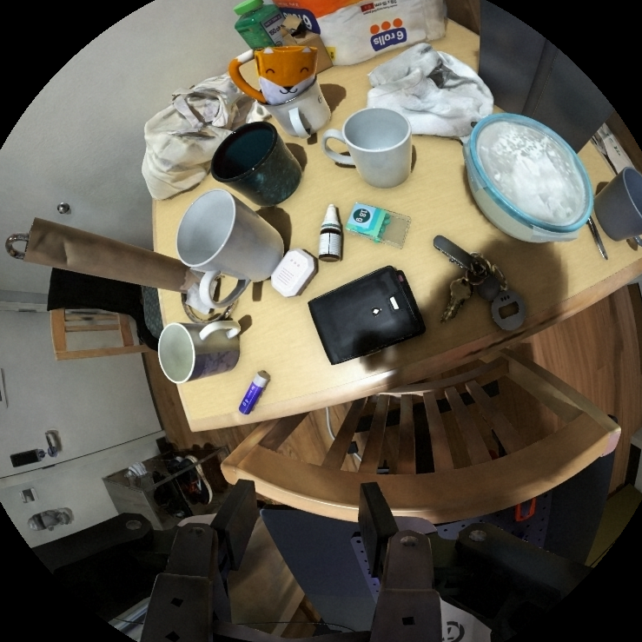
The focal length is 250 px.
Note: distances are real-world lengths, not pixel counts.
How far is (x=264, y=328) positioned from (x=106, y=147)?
0.885 meters

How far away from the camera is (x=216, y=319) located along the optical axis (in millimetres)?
358

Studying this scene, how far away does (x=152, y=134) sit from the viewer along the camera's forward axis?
0.892 ft

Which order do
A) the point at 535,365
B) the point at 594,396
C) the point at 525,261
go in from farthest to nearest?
the point at 594,396 > the point at 535,365 > the point at 525,261

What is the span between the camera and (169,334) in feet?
0.976

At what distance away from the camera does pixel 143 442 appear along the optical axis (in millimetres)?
1289

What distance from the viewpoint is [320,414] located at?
3.671ft

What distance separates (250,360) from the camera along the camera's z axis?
34.6 cm

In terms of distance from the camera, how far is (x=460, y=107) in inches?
8.13

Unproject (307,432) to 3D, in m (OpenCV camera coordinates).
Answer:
(-0.063, 0.537, 1.135)

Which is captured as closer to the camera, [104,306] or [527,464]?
[527,464]

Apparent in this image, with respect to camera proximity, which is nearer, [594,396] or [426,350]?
[426,350]

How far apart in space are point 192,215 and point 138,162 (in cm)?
77.9

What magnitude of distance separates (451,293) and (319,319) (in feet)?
0.509

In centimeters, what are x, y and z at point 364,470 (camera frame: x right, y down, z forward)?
(5.0, 17.1, 25.1)

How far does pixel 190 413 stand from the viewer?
0.388 metres

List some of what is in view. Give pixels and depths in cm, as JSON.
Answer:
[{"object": "large white mug", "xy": [216, 227], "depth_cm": 29.2}, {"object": "brown cardboard tube", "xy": [58, 238], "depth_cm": 13.2}, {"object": "chair", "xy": [577, 449], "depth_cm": 12.9}, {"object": "black wallet", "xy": [373, 312], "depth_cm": 26.4}]

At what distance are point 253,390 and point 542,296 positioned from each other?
396 millimetres
